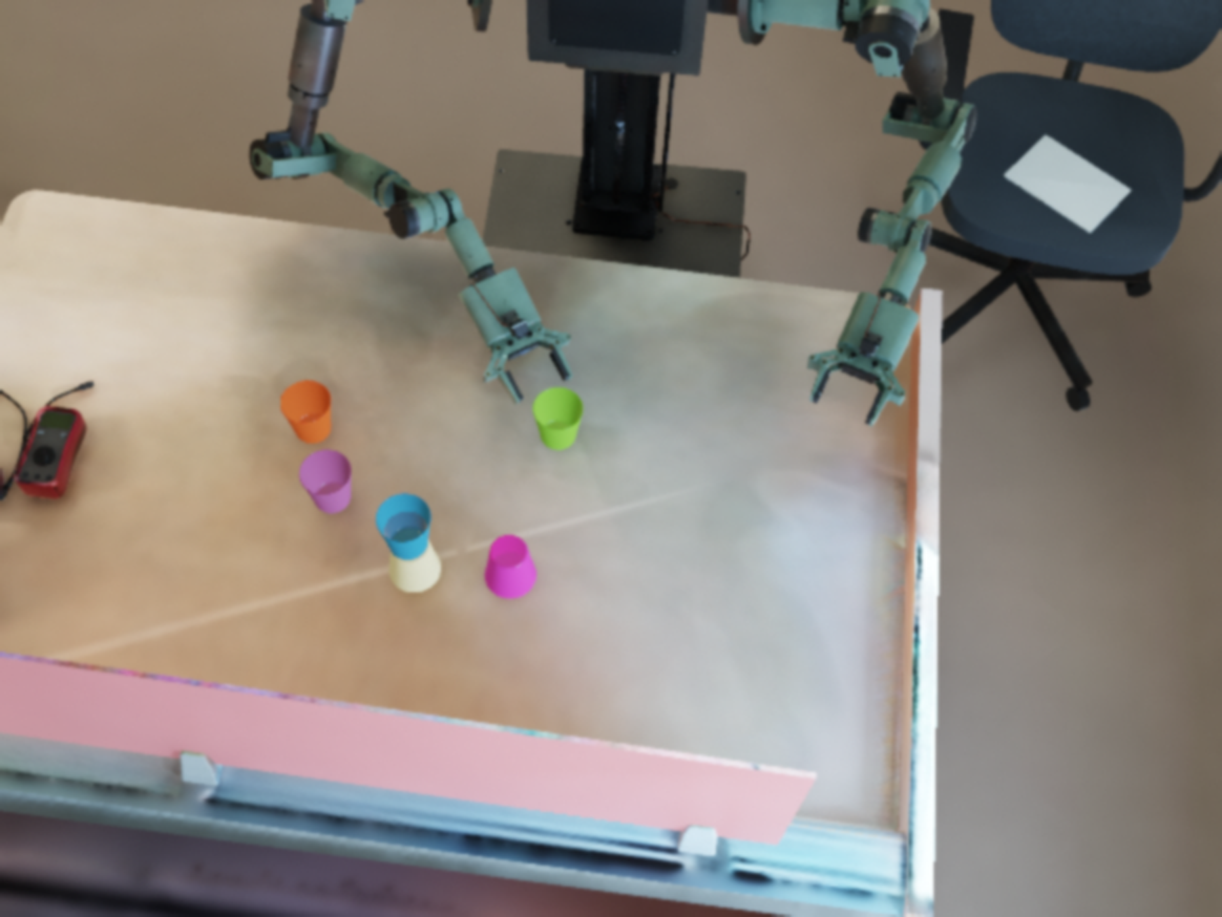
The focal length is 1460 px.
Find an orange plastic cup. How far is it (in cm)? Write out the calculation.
Pixel: (316, 404)
Edges: (305, 380), (305, 442)
Apparent size = 442 - 380 = 62 px
Physical size: about 9.7 cm
Distance = focal length * physical size / apparent size = 1460 * 9.7 / 62 = 228.4 cm
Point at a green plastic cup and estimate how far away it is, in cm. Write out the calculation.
Pixel: (554, 426)
Edges: (557, 388), (557, 450)
Apparent size = 450 - 388 = 62 px
Physical size: about 9.8 cm
Distance = focal length * physical size / apparent size = 1460 * 9.8 / 62 = 230.8 cm
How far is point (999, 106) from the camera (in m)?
3.056
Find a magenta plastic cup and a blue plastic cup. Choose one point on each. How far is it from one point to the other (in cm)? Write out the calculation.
Magenta plastic cup: at (505, 581), depth: about 215.0 cm
Blue plastic cup: at (405, 518), depth: about 211.0 cm
Difference in the image plane: about 16.9 cm
Depth difference = 215.0 - 211.0 = 4.0 cm
Straight-line distance = sqrt(difference in the image plane^2 + depth difference^2) = sqrt(16.9^2 + 4.0^2) = 17.4 cm
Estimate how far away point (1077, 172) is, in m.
2.966
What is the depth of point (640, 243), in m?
2.984
